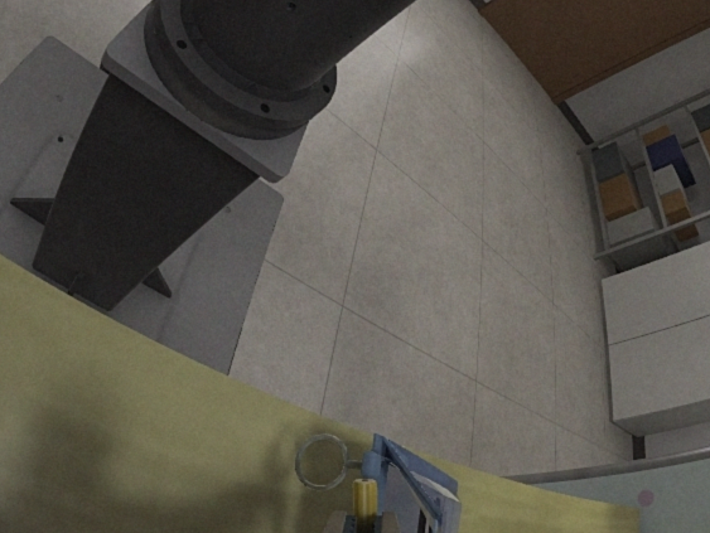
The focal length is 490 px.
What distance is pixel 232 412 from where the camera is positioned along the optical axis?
0.192 meters

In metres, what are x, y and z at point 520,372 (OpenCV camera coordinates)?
(0.637, 0.416, 1.786)

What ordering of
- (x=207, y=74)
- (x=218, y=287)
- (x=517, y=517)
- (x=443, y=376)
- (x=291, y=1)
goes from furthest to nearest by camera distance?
(x=443, y=376) → (x=218, y=287) → (x=517, y=517) → (x=207, y=74) → (x=291, y=1)

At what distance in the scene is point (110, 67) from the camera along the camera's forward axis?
0.234m

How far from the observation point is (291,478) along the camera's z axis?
0.653ft

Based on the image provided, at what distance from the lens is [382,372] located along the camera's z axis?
4.251 ft

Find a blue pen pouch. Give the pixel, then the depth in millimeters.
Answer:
(409, 493), 198 millimeters

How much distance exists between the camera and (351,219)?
1404 mm

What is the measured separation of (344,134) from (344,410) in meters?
0.847

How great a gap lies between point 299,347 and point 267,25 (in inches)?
38.30

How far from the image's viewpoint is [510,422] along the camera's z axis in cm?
163.5

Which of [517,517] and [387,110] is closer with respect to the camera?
[517,517]

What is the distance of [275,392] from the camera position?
1053mm

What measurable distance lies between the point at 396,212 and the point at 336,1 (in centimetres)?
136.5

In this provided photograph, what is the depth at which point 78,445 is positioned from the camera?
14.5 centimetres

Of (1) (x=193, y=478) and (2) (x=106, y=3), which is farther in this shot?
(2) (x=106, y=3)

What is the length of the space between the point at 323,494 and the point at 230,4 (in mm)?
243

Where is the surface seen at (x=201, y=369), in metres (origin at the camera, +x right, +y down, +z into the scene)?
(-0.063, 0.042, 0.189)
